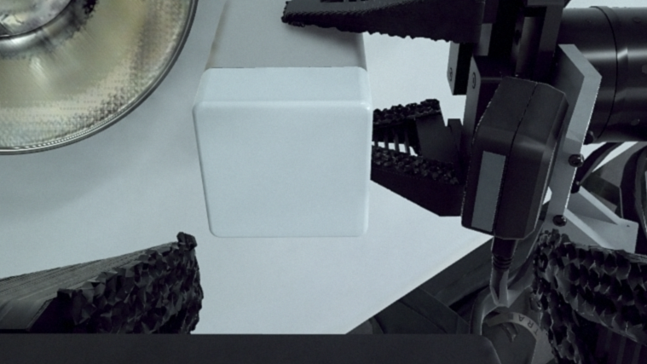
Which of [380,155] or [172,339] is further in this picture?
[380,155]

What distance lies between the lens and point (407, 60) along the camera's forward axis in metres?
0.509

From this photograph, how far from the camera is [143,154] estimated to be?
1.391 ft

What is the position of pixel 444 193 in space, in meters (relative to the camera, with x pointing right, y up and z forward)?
(0.051, -0.005, 0.281)

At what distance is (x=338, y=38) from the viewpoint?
0.249 metres

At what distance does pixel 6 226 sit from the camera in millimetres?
397

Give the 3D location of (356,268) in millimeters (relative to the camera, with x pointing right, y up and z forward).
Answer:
(30, -78, 592)

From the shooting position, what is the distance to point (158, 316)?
0.117 metres

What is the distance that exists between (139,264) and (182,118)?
1.089 feet

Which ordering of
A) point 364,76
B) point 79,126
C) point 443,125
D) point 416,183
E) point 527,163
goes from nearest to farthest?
point 527,163 → point 364,76 → point 416,183 → point 443,125 → point 79,126

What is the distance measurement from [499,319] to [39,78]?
3.280ft

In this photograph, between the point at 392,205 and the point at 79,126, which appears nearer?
the point at 79,126

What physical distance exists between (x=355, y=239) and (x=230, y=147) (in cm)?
36.1

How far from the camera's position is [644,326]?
106mm

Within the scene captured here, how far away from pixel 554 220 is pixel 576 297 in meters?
0.085

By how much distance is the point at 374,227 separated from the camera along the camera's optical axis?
0.579 m

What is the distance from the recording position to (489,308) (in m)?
1.059
